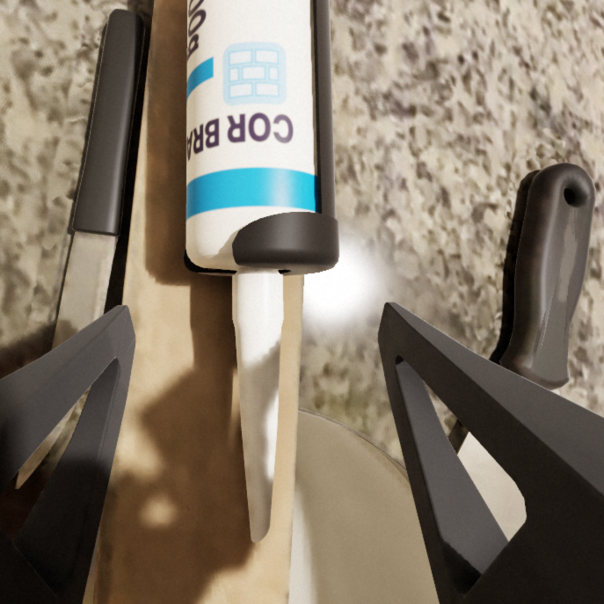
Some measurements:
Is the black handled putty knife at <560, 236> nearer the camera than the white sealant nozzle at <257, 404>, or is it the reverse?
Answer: The white sealant nozzle
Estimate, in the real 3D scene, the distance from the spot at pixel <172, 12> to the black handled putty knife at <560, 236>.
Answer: 0.209 m
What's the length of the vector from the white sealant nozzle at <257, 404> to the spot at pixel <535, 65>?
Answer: 0.246 m
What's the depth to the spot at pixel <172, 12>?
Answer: 0.150 m
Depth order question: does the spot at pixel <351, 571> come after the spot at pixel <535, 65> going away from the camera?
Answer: Yep
